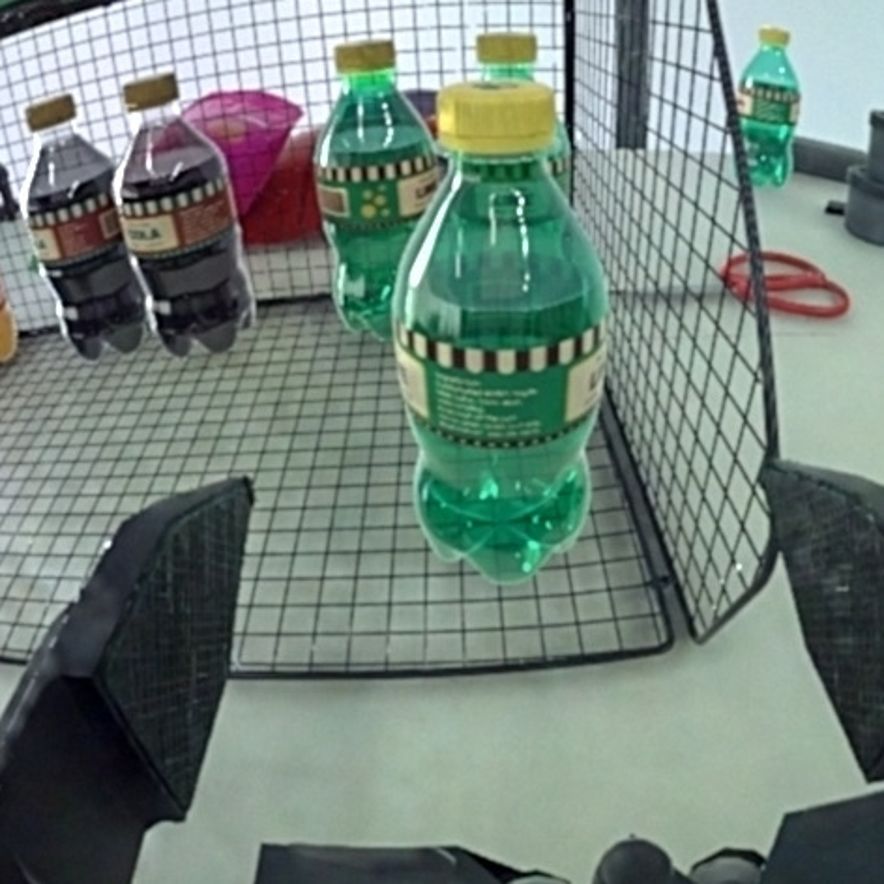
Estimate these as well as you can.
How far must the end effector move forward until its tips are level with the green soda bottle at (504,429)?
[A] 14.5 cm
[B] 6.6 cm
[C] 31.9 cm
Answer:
B
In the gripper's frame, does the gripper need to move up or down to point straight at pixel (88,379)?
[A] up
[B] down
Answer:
B
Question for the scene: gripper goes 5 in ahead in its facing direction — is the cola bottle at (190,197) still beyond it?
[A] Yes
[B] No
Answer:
A
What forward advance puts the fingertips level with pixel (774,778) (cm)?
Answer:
0.5 cm
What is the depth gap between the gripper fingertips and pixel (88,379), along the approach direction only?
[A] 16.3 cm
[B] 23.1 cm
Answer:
B
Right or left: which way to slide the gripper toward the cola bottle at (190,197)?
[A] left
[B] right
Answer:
A
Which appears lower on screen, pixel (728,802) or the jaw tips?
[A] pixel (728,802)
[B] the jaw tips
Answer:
A
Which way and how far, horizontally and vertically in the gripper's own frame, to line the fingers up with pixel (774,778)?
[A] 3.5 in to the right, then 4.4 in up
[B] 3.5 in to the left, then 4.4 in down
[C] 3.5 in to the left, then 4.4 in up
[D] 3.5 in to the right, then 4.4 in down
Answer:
D
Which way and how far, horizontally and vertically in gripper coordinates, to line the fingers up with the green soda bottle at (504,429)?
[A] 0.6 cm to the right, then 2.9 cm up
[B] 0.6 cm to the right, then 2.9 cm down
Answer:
B
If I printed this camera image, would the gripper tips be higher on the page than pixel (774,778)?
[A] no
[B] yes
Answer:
B
